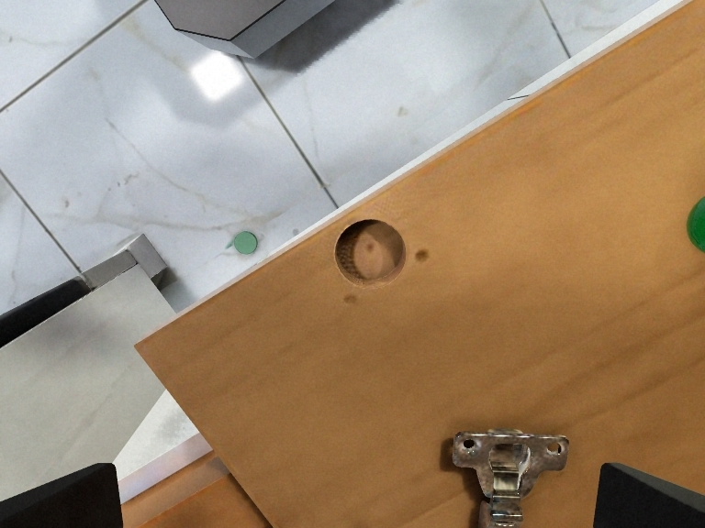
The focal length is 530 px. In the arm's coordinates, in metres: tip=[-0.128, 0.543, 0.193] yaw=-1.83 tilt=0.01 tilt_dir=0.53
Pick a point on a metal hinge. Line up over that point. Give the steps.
Metal hinge: pixel (518, 464)
Where the gripper would land: (356, 289)
Gap right in the picture ≈ 0.066 m
Gap up in the picture ≈ -0.073 m
Picture right, in the arm's axes = (cos(yaw), sin(yaw)) = (cos(-1.83), sin(-1.83)) = (-0.256, -0.967)
Picture up, in the arm's axes = (-sin(yaw), cos(yaw)) = (0.967, -0.256)
Move = gap right · picture right + gap up · picture up = 0.066 · (-0.256, -0.967) + (-0.073) · (0.967, -0.256) = (-0.087, -0.045) m
Target = tip + move = (-0.128, 0.543) + (-0.087, -0.045) = (-0.215, 0.498) m
Length of the move = √((-0.087)² + (-0.045)²) = 0.098 m
Lined up before moving (within 0.02 m)? 0.098 ≥ 0.02, so no
